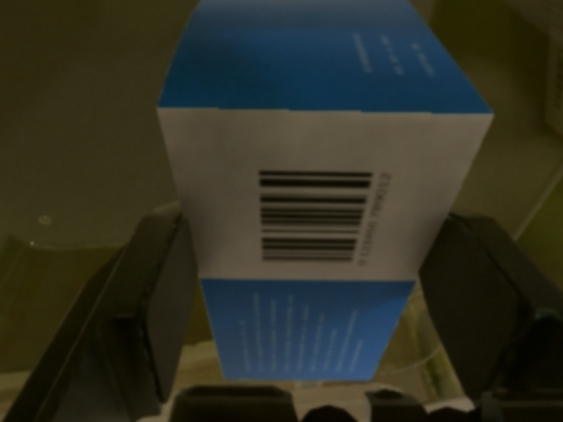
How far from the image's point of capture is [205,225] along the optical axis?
0.284 feet

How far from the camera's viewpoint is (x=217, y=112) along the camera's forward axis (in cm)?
6.5

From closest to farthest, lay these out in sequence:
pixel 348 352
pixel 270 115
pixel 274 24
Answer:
pixel 270 115 < pixel 274 24 < pixel 348 352

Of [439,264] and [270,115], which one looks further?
[439,264]

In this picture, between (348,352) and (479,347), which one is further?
(348,352)

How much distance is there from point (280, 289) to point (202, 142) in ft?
0.172

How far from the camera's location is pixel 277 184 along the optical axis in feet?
0.253

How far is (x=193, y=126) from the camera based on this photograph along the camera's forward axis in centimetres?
6.7

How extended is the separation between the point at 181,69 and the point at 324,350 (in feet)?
0.348

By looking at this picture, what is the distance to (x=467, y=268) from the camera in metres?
0.076

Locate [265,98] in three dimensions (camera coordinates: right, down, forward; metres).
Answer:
(-0.003, -0.021, 0.066)

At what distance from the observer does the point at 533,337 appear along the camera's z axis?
0.062 meters

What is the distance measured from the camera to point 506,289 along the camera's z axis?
63 mm

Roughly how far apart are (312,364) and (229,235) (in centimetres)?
7.9

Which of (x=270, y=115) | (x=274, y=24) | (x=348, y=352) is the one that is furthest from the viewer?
(x=348, y=352)

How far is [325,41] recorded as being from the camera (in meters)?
0.082

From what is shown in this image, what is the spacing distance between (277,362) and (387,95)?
0.360ft

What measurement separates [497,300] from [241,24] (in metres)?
0.077

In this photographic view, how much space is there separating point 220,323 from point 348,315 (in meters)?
0.040

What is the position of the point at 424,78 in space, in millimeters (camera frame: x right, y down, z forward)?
(28, -27, 73)

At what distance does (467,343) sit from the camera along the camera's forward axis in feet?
0.248

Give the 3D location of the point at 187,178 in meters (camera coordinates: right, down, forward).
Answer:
(-0.019, -0.007, 0.076)
